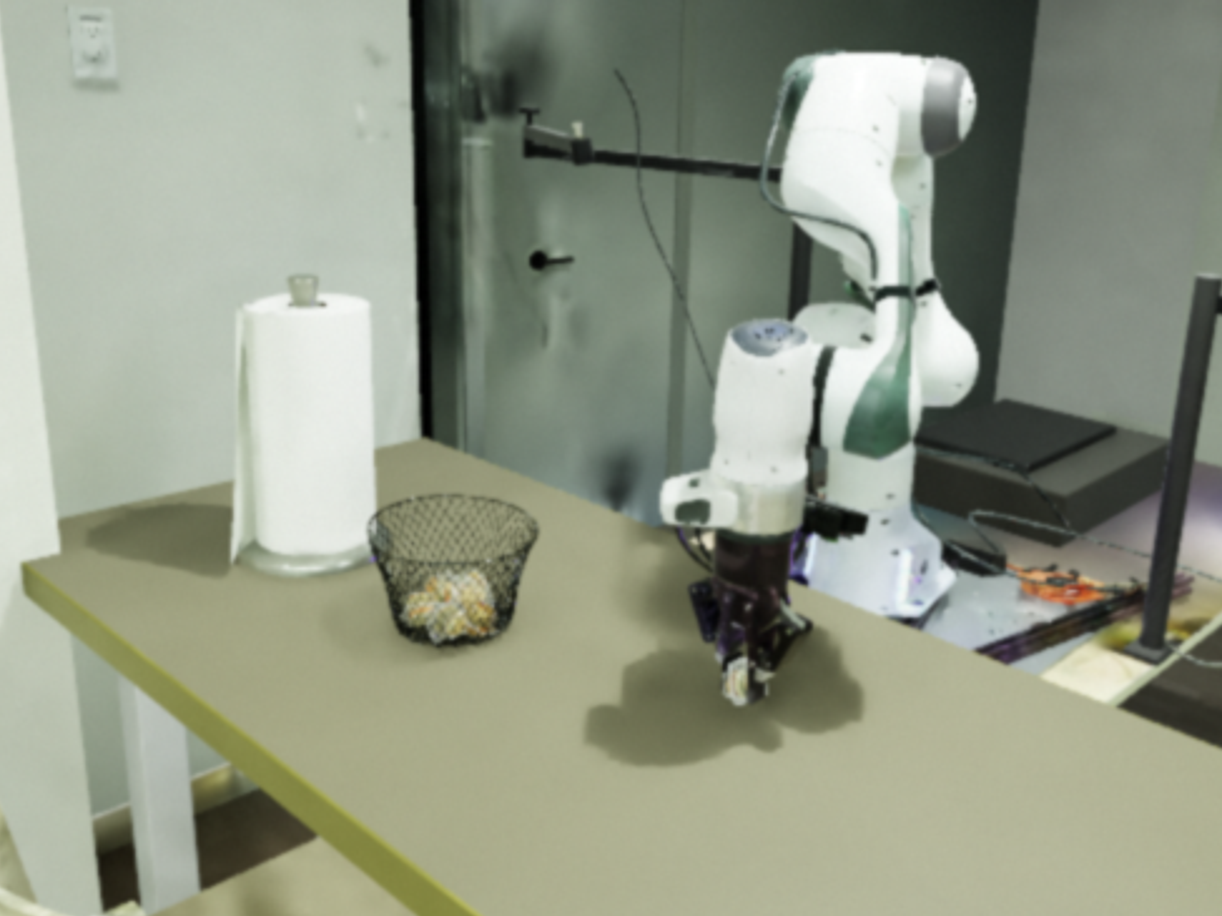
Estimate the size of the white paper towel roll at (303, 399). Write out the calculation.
Actual size: about 29.3 cm
Edge pixels: (303, 309), (303, 554)
Apparent size = 554 - 309 = 245 px
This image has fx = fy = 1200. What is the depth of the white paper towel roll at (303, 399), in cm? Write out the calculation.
Distance from the camera = focal length * actual size / apparent size = 1200 * 29.3 / 245 = 143.5 cm
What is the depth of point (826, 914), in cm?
88.6
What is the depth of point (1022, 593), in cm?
172.3
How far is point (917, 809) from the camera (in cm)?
101.9
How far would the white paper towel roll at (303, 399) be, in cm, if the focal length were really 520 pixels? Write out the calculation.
Distance from the camera = focal length * actual size / apparent size = 520 * 29.3 / 245 = 62.2 cm
